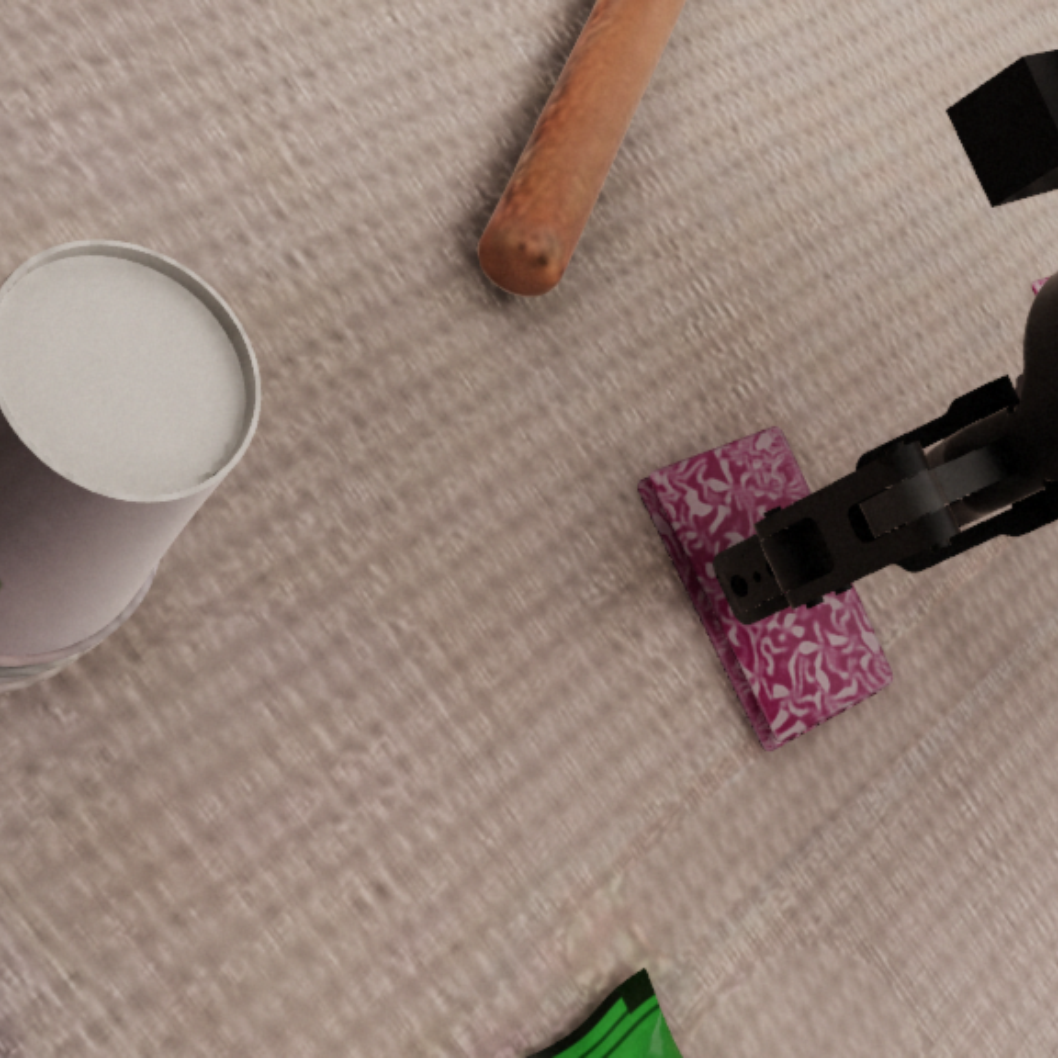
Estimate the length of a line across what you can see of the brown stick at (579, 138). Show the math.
True size ≈ 2.5 cm
Opposite edges: (538, 118), (616, 156)
Size in the image = √((616 − 538)² + (156 − 118)²) = 87 px
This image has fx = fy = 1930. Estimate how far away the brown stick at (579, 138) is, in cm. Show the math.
Depth = focal length × true size / size in the image = 1930 × 2.5 / 87 = 55.5 cm
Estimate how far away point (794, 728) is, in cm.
55.8
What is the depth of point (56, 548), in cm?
36.2
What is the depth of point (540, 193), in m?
0.539
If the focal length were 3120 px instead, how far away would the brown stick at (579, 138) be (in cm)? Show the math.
Depth = focal length × true size / size in the image = 3120 × 2.5 / 87 = 89.7 cm
